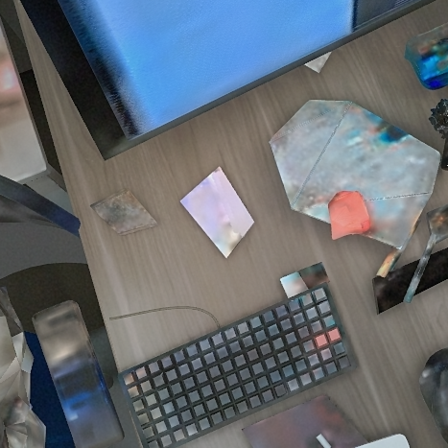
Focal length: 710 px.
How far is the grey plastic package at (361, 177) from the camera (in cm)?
97.6
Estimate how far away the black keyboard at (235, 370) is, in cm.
96.1
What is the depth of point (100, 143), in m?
0.85
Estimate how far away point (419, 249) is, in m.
0.99
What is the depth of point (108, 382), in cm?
124.9
